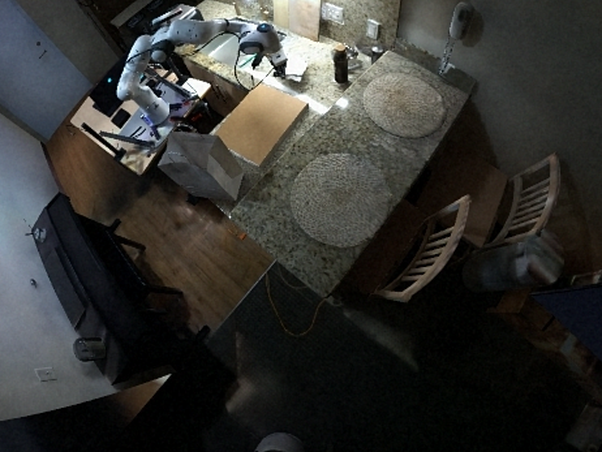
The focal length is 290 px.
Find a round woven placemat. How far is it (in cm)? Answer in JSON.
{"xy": [353, 197], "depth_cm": 107.4}
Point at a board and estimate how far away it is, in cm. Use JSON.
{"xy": [279, 0], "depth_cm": 142.3}
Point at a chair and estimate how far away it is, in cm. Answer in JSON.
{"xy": [465, 168], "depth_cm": 139.1}
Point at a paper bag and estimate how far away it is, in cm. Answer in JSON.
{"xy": [203, 156], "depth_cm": 119.3}
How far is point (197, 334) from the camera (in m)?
1.860
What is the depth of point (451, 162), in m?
1.411
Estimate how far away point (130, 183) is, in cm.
235.7
